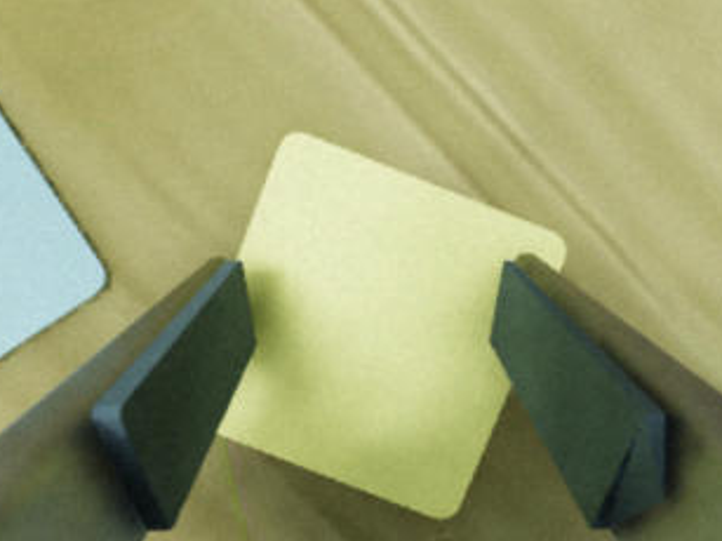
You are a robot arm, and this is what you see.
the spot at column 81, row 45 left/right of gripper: Left
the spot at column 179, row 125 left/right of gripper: Left
